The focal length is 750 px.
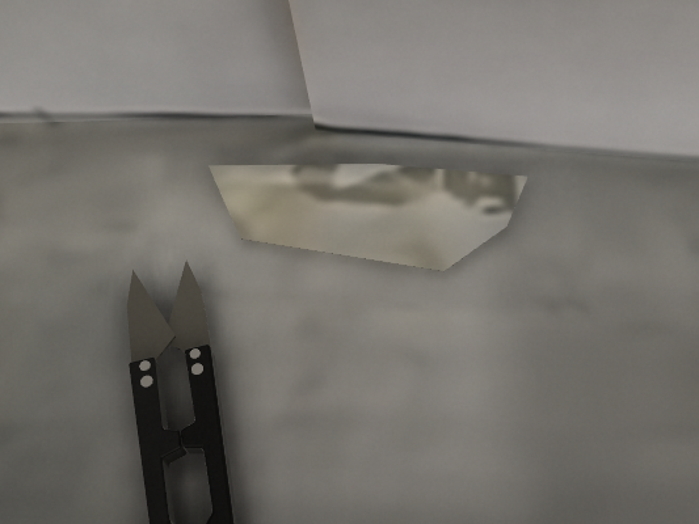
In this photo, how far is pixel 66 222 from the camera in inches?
10.60

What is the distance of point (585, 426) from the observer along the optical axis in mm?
221

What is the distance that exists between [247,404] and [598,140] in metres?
0.151

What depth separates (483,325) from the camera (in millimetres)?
240

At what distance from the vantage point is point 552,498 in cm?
21.1

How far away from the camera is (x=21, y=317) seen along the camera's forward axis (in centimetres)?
25.0

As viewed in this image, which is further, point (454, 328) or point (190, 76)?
point (190, 76)

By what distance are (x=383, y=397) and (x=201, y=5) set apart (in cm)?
13.3

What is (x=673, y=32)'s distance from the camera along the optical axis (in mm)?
207

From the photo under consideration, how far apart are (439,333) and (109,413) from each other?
10.5cm

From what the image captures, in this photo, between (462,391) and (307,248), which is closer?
(462,391)

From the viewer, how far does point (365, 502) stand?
0.213 metres

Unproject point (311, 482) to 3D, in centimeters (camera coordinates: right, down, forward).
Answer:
(-1.1, 6.4, 21.7)

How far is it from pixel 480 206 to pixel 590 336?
0.058 metres

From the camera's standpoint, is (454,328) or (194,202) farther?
(194,202)

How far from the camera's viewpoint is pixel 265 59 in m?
0.258

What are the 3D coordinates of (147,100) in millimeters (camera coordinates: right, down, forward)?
(-75, -60, 280)
